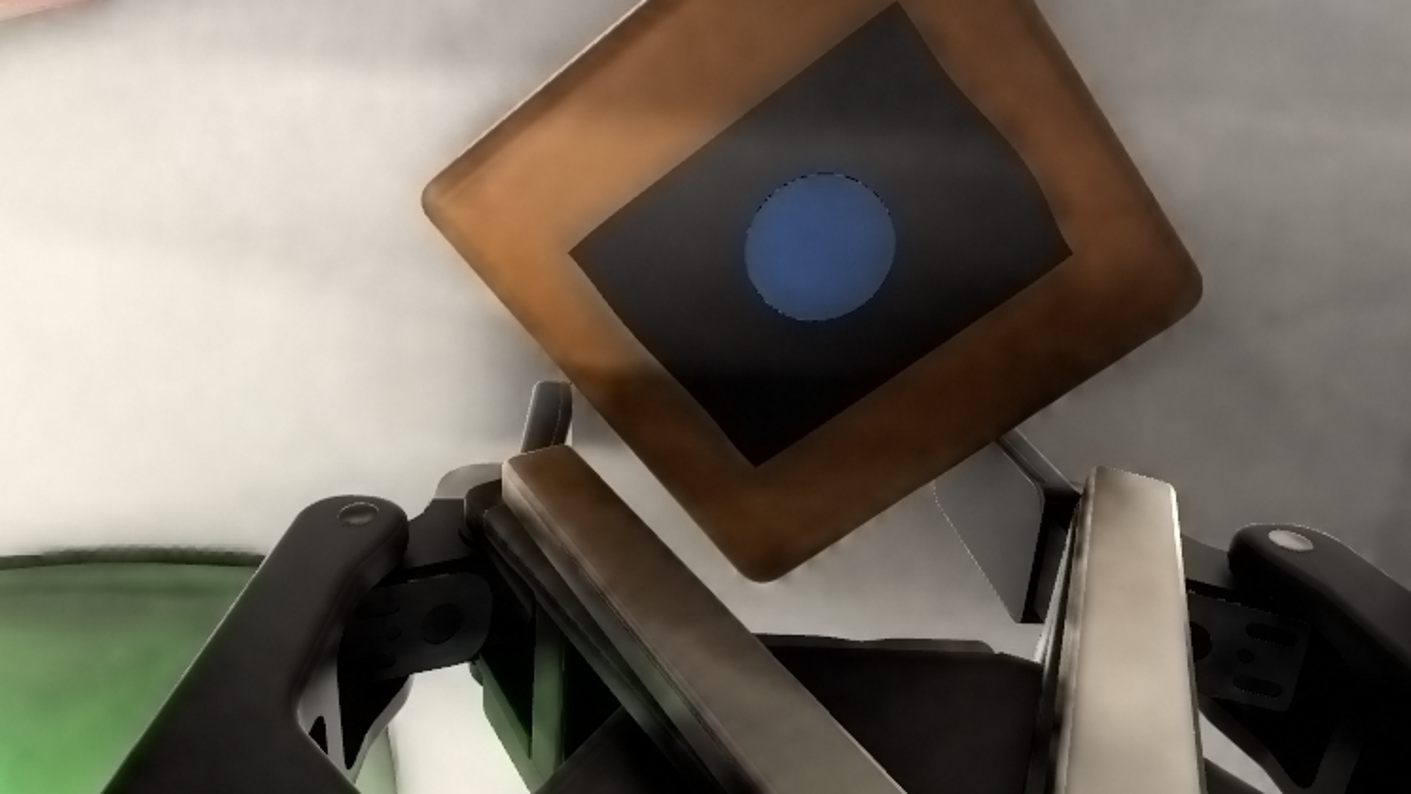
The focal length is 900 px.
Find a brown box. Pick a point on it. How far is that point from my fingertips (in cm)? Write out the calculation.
Where the fingertips would meet: at (755, 420), depth ≈ 17.2 cm
Brown box: at (824, 173), depth ≈ 12.8 cm
Forward = object depth - fingertip depth = 12.8 - 17.2 = -4.4 cm
Right of the fingertips ≈ 0.4 cm
Down from the fingertips ≈ -4.1 cm
Straight-line distance = √(forward² + right² + down²) = √((-4.4)² + 0.4² + (-4.1)²) = 6.0 cm
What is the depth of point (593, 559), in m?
0.092
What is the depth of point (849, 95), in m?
0.125
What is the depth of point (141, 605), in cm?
17.7
